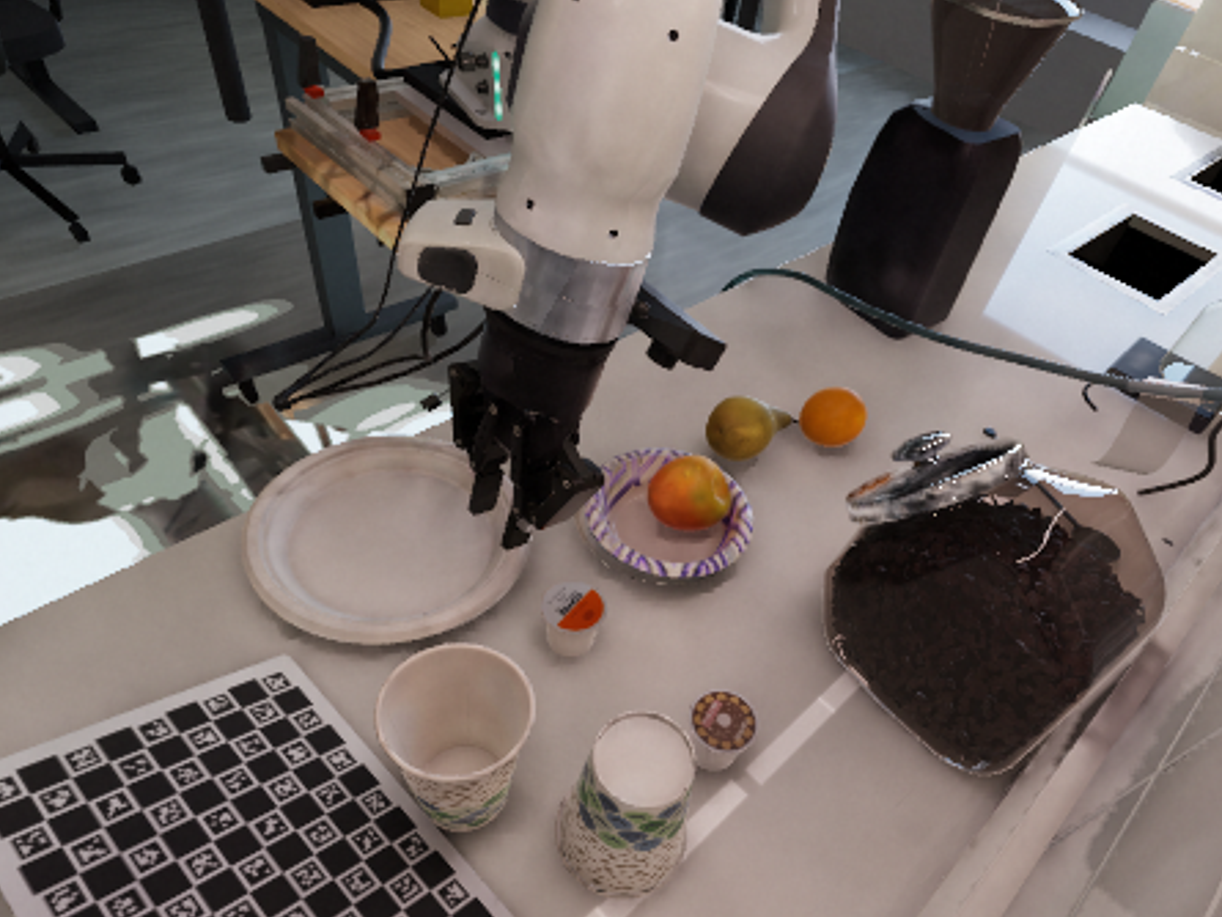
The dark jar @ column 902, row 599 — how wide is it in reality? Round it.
The dark jar @ column 902, row 599: about 0.15 m.

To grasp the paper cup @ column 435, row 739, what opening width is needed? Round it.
About 0.09 m, judging by the image.

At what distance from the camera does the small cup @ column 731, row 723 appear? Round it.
It's about 0.54 m away.

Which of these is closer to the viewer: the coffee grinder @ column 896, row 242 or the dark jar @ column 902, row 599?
It's the dark jar.

